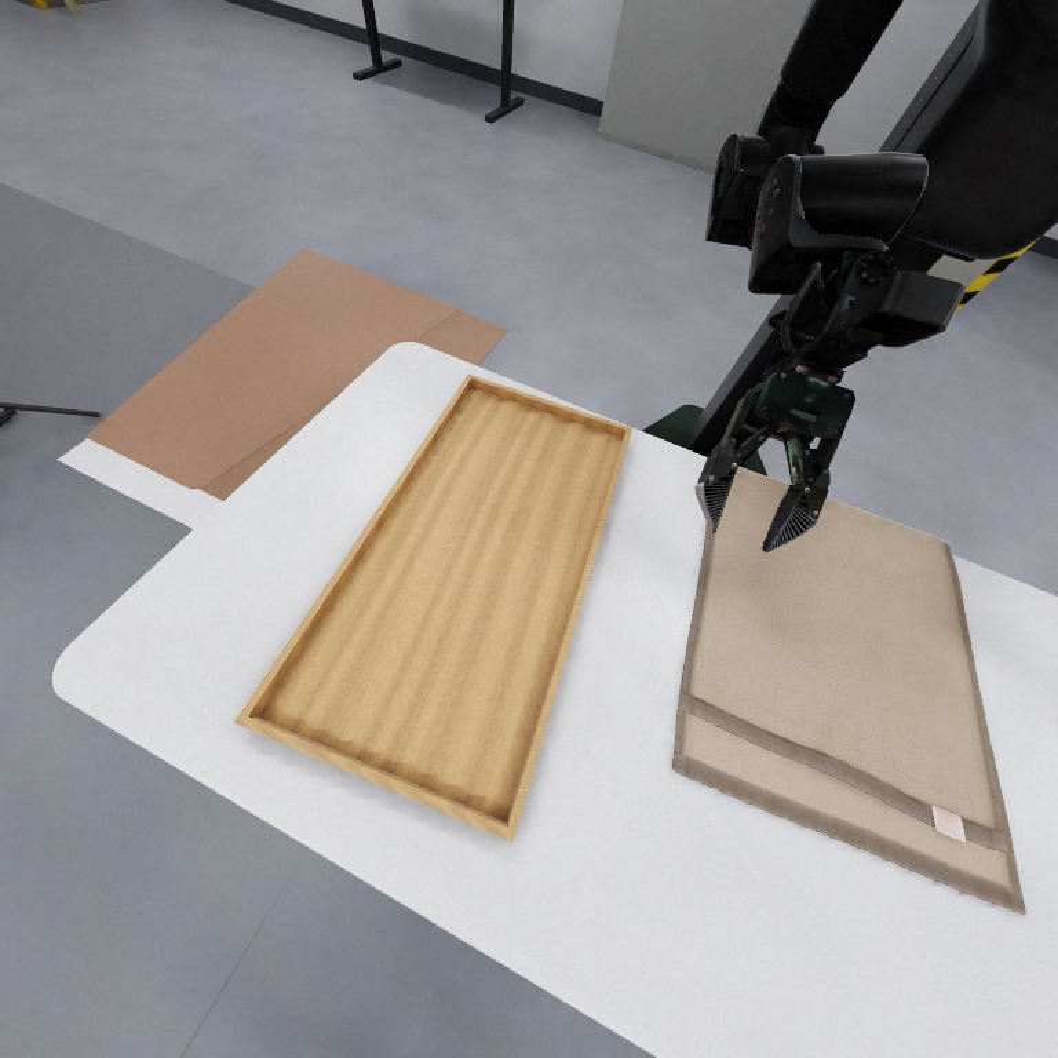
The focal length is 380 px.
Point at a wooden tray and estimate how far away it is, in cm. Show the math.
Location: (471, 591)
Edge pixels: (382, 770), (535, 409)
Size in the image = sqrt((535 - 382)^2 + (770 - 409)^2) = 392 px
Physical size: about 47.5 cm
Distance from the camera = focal length * physical size / size in the image = 380 * 47.5 / 392 = 46.0 cm
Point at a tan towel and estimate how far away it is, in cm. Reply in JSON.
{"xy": [834, 642], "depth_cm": 44.2}
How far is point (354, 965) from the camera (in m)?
0.826
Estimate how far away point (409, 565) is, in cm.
43.1
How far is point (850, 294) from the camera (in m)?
0.331
